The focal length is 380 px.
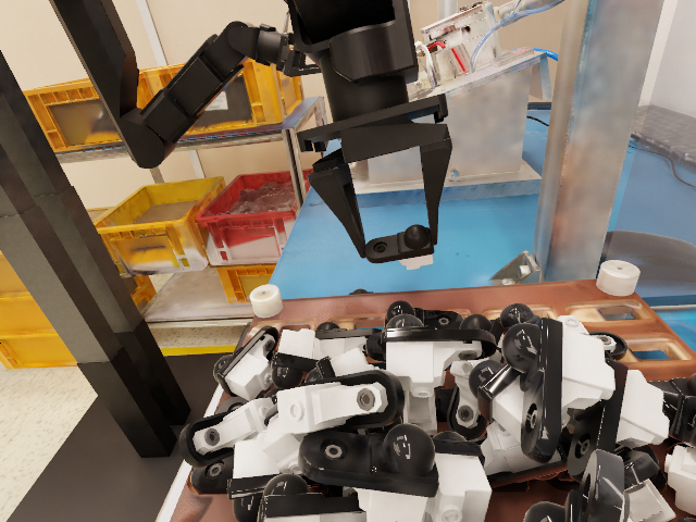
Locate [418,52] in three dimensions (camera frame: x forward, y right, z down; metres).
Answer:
(0.625, 0.115, -0.342)

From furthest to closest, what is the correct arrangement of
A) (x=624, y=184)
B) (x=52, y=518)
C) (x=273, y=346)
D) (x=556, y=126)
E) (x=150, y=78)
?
(x=150, y=78)
(x=52, y=518)
(x=624, y=184)
(x=556, y=126)
(x=273, y=346)

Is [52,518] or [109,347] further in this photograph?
[52,518]

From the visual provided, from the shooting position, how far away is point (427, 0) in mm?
1719

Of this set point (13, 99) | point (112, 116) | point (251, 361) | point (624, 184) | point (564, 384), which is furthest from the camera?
point (112, 116)

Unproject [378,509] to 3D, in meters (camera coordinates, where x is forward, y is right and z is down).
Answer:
(0.146, 0.012, 0.095)

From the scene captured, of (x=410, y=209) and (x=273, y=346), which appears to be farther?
(x=410, y=209)

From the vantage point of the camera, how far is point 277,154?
2.143 metres

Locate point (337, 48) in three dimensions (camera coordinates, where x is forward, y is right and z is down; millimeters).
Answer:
(239, -6, -133)

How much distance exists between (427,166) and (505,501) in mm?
193

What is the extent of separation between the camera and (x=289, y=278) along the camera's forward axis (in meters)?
0.452

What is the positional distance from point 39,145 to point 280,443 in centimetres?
79.8

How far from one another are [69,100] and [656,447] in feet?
5.192

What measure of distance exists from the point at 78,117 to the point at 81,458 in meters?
1.027

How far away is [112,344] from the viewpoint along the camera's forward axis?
82.9 centimetres

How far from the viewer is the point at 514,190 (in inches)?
22.40

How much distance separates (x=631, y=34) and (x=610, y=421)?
24.0cm

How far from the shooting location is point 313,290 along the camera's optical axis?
16.72 inches

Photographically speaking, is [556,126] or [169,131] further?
[169,131]

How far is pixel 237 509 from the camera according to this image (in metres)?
0.174

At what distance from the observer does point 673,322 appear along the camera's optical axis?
0.321 meters

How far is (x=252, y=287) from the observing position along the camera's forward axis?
167.2 cm

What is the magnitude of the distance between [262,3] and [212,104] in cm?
92.1
